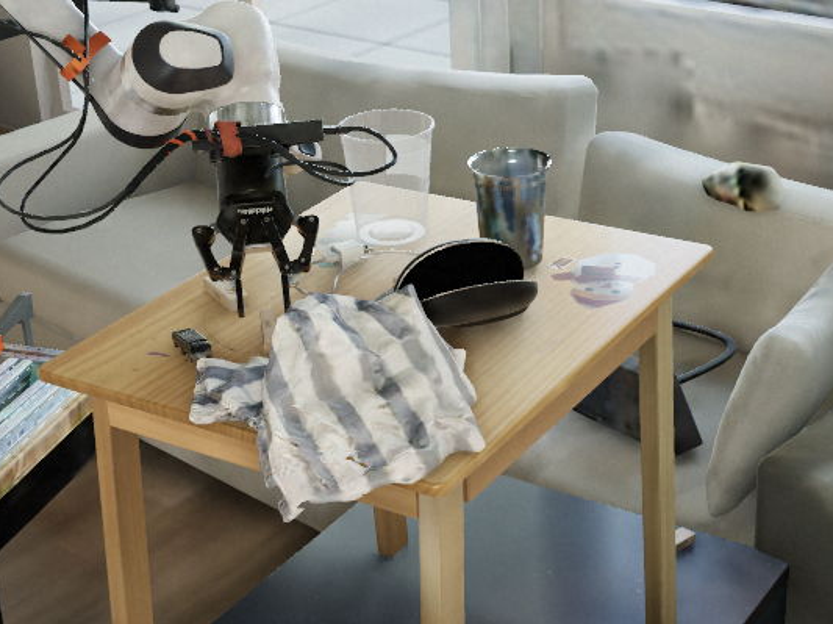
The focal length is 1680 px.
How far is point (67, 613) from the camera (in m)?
2.993
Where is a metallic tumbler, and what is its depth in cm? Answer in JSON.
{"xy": [513, 222], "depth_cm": 188.7}
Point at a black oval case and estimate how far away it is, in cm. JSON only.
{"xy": [454, 272], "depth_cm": 181.2}
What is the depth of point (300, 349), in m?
1.632
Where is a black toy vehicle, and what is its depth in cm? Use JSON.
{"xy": [180, 340], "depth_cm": 177.1}
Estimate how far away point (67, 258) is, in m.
3.526
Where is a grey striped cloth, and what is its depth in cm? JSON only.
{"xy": [333, 344], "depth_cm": 163.0}
